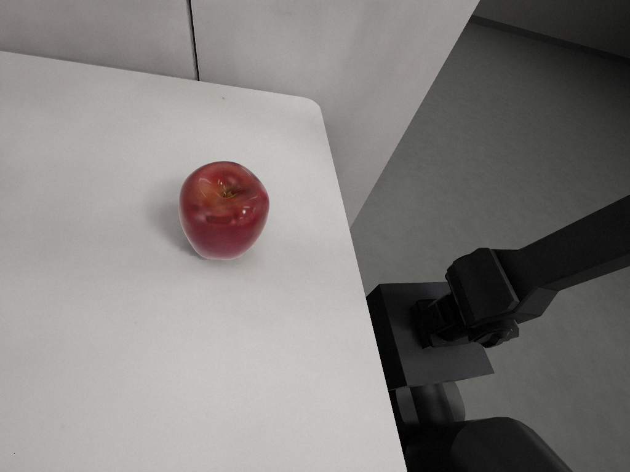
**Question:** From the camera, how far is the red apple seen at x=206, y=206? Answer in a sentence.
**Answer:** From the viewpoint of this photo, the red apple seen at x=206, y=206 is 20.5 cm away.

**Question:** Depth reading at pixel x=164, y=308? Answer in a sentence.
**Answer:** The range from the camera to pixel x=164, y=308 is 23.5 cm.

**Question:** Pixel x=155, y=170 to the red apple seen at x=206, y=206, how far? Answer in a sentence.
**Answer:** Pixel x=155, y=170 and the red apple seen at x=206, y=206 are 15.6 cm apart.

